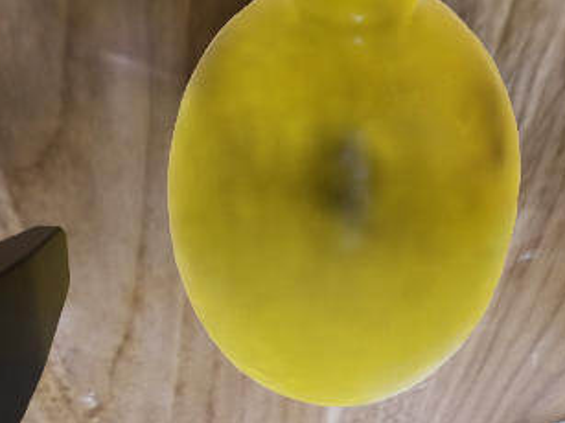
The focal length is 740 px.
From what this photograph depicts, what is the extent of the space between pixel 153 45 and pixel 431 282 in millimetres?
68

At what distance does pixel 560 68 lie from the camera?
0.494 feet

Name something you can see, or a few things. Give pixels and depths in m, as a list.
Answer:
- yellow lemon (354, 238): 0.096 m

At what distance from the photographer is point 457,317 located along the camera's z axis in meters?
0.112

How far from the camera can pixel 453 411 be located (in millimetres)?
261

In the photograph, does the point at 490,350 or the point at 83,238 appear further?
the point at 490,350

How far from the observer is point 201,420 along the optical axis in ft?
0.802

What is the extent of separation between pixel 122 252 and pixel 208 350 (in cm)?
5.0

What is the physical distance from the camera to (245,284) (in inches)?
4.15

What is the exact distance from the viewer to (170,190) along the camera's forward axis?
0.378 feet

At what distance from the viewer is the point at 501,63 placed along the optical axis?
14.8cm

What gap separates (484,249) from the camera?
0.347 feet

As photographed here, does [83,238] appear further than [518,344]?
No

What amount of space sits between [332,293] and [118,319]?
11.0 cm

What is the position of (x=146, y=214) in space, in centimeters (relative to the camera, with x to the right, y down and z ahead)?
(-3.1, 0.0, 16.9)

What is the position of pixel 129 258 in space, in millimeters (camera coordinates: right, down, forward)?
(-37, 11, 180)

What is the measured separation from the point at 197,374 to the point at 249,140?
0.141 meters
